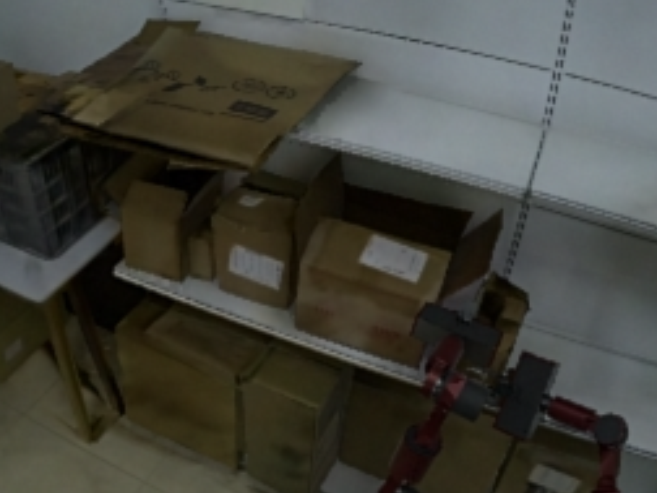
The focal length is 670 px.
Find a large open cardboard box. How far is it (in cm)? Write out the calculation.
Position in the image: (405, 267)
Endpoints: (294, 232), (458, 291)
Size in the image = sqrt((458 - 294)^2 + (291 - 232)^2) = 174 px
Real size ≈ 34.9 cm
Distance from the camera = focal length * real size / size in the image = 670 * 34.9 / 174 = 134.4 cm
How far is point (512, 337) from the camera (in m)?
1.236
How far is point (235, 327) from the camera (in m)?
1.690
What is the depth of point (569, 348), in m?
1.388
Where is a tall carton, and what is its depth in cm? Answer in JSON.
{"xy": [311, 387], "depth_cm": 149.2}
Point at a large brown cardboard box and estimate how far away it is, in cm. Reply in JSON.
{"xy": [212, 431], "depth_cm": 173.6}
